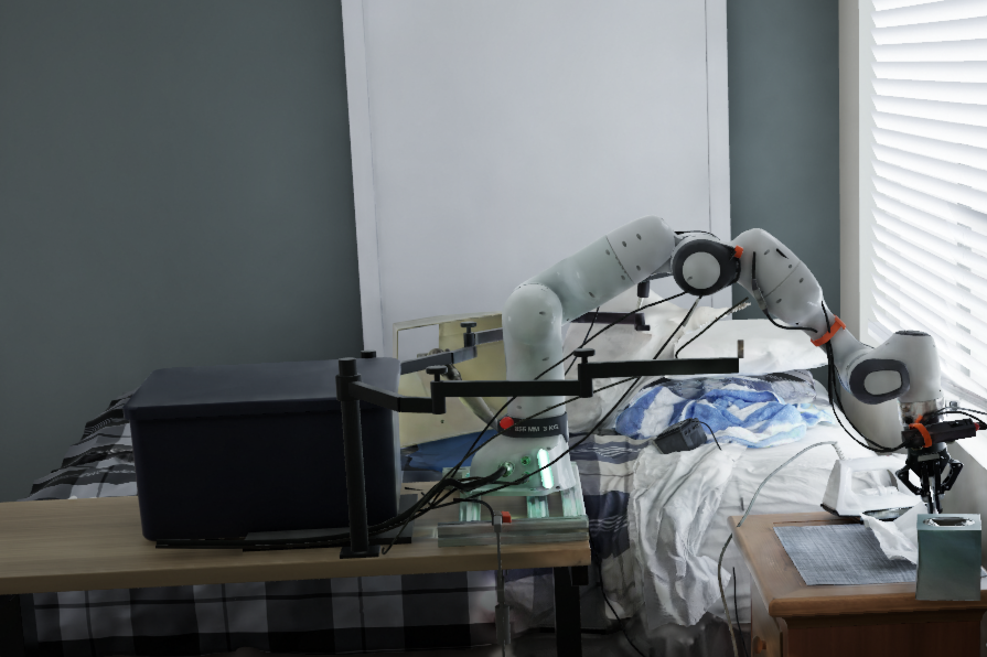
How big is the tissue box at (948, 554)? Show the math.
Physical span ≈ 16.1 cm
Endpoints: (948, 513), (948, 600)
Apparent span = 600 − 513 = 87 px
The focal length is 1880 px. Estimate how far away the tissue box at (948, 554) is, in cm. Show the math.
Distance from the camera = focal length × physical span ÷ apparent span = 1880 × 16.1 ÷ 87 = 347.9 cm
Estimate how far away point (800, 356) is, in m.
4.647
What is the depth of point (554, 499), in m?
3.722
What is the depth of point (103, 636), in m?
4.167
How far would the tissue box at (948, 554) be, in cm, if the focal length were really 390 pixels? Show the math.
Distance from the camera = focal length × physical span ÷ apparent span = 390 × 16.1 ÷ 87 = 72.2 cm
